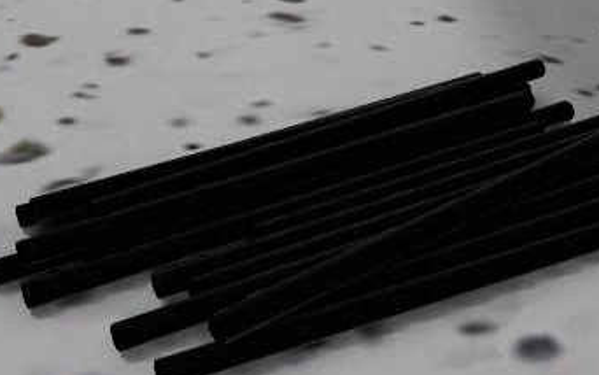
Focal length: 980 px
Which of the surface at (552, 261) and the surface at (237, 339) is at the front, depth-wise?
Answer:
The surface at (237, 339)
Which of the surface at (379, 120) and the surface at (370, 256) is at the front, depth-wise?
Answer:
The surface at (370, 256)
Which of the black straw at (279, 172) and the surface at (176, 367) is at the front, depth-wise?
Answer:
The surface at (176, 367)
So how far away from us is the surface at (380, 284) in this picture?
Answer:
About 17.0 cm
